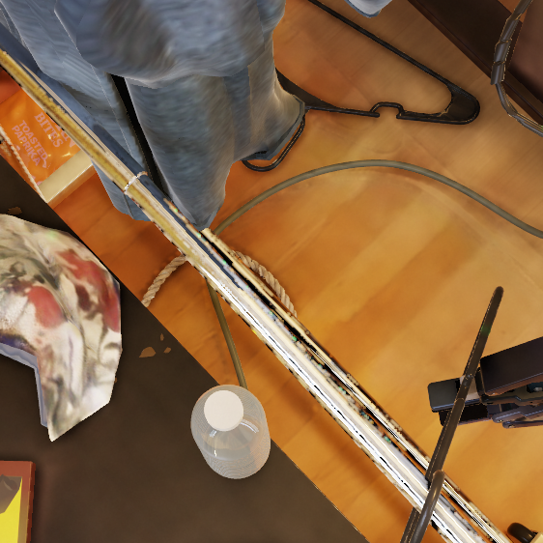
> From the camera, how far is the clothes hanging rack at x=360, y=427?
3ft from the camera.
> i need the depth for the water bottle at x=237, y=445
About 4ft from the camera.
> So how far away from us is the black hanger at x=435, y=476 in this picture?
The camera is 3ft from the black hanger at x=435, y=476.
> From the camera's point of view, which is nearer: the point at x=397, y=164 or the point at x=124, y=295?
The point at x=124, y=295.
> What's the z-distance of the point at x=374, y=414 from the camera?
I'd estimate 5ft.
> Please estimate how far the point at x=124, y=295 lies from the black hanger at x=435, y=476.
Just about 2ft.
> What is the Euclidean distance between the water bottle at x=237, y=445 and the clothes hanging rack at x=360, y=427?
approx 1ft
